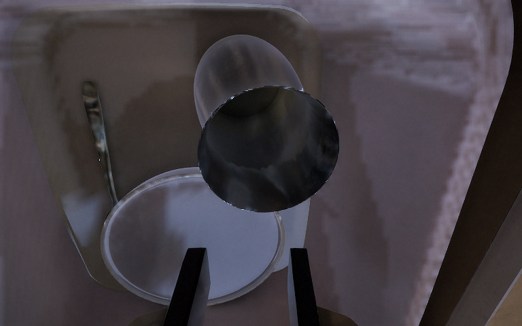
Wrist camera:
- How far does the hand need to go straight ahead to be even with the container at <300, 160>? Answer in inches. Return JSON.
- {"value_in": 3.7}
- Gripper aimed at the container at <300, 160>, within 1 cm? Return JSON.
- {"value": false}
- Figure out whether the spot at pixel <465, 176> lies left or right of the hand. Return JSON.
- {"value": "right"}
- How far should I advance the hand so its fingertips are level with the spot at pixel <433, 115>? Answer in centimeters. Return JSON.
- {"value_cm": 6.9}
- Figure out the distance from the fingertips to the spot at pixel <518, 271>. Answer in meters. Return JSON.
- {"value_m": 0.145}
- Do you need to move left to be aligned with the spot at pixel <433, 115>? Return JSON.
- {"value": false}
